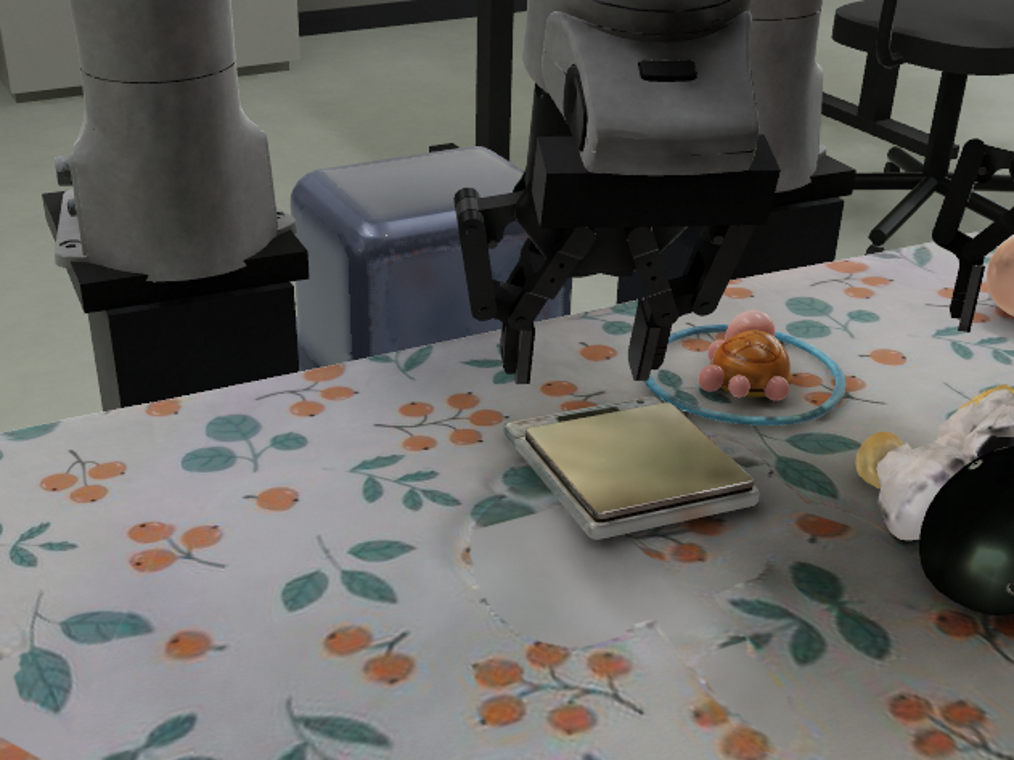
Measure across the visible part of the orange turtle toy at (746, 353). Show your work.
Actual size ≈ 5.4 cm
Edge pixels: (709, 350), (788, 357)
Apparent size = √((788 − 709)² + (357 − 350)²) = 79 px
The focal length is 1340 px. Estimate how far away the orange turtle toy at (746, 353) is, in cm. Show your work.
Depth = focal length × actual size ÷ apparent size = 1340 × 5.4 ÷ 79 = 91.6 cm
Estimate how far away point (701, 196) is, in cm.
51.3
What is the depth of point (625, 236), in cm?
60.6
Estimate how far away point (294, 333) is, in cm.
103.2
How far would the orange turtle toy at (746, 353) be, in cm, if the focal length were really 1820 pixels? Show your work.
Depth = focal length × actual size ÷ apparent size = 1820 × 5.4 ÷ 79 = 124.4 cm
